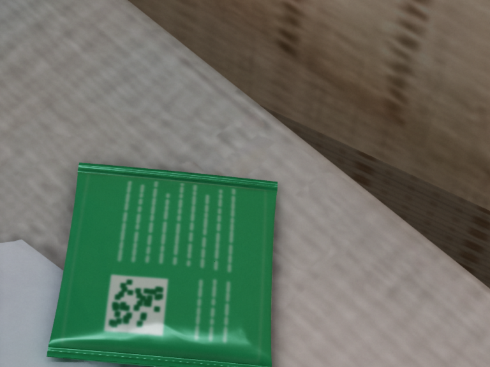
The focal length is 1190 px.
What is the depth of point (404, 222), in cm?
48.2
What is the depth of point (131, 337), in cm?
42.9
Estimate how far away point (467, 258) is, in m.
0.711
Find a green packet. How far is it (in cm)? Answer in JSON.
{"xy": [177, 269], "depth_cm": 44.5}
